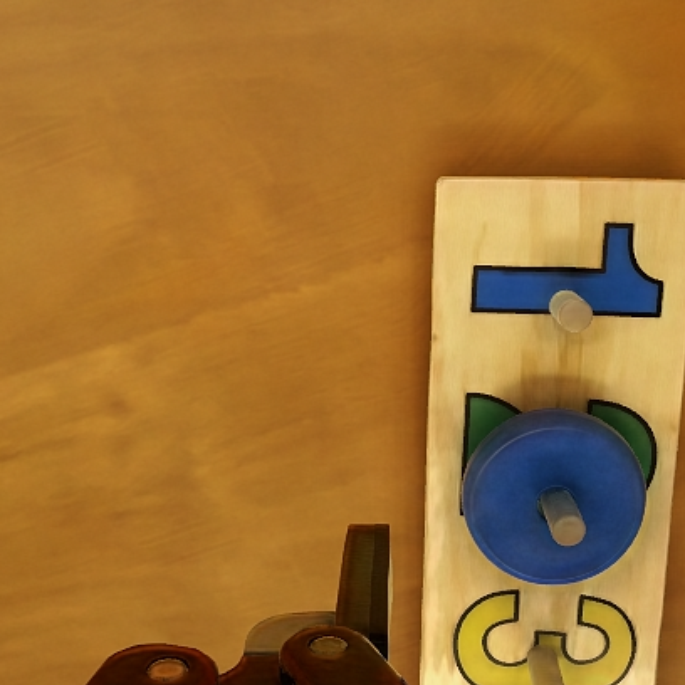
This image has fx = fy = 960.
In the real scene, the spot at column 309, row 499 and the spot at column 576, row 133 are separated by 10.1 cm, point to point.
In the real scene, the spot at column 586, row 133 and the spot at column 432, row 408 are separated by 6.7 cm, point to point.
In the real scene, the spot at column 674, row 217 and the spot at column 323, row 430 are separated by 8.9 cm, point to point.
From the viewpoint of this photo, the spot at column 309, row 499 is 22.5 cm away.
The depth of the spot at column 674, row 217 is 19.4 cm.
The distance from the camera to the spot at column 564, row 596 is 21.4 cm.
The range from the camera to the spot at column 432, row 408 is 20.6 cm.
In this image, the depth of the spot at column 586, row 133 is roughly 20.2 cm.
